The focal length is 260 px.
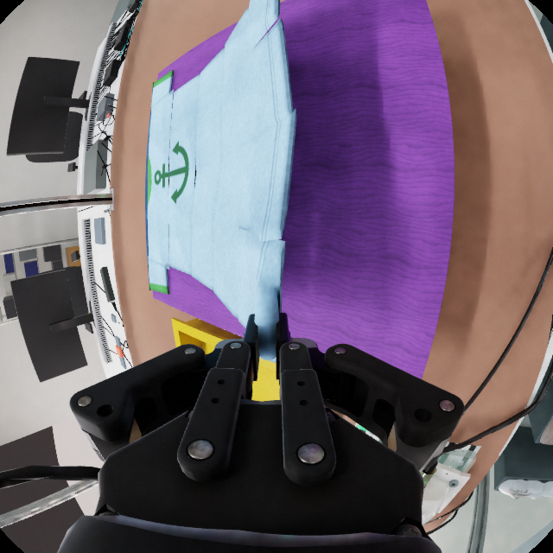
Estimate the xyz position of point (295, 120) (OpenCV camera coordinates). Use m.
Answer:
(0.012, -0.099, 0.143)

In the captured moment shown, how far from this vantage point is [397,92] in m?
0.169

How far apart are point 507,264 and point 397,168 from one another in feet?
0.625

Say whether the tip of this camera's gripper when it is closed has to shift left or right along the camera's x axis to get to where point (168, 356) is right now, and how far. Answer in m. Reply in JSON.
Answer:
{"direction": "left", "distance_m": 0.038}

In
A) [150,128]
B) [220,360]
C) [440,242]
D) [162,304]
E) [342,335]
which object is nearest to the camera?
[220,360]

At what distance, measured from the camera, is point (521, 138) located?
0.174 meters

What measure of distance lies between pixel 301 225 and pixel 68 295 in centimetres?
146.3

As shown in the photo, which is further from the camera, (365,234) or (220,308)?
(220,308)

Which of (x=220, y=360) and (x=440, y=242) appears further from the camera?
(x=440, y=242)

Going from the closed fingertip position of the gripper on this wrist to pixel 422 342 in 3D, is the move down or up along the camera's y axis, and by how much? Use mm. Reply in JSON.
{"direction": "down", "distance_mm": 28}

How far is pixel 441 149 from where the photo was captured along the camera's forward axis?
0.532 ft

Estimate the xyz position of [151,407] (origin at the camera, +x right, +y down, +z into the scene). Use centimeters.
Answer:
(-4.9, 5.2, 8.5)

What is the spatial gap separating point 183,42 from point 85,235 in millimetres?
991

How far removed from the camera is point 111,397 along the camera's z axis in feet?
0.214

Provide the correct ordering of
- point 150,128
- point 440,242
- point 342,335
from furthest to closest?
point 150,128
point 342,335
point 440,242

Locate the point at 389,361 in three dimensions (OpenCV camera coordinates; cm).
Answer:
(10.9, 8.2, 22.3)

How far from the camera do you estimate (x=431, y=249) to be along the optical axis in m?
0.185

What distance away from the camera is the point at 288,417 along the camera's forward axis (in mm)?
60

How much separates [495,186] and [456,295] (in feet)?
0.470

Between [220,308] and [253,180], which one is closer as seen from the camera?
[253,180]

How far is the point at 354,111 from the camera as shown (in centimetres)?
19.6

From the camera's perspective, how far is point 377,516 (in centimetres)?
3.4

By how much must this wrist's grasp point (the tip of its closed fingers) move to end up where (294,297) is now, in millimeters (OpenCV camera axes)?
(24, -9, 125)

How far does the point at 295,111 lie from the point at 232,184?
0.335 feet

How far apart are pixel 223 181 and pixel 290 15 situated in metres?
0.236

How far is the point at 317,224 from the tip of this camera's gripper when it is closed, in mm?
131

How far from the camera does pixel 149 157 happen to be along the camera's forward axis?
39.5cm
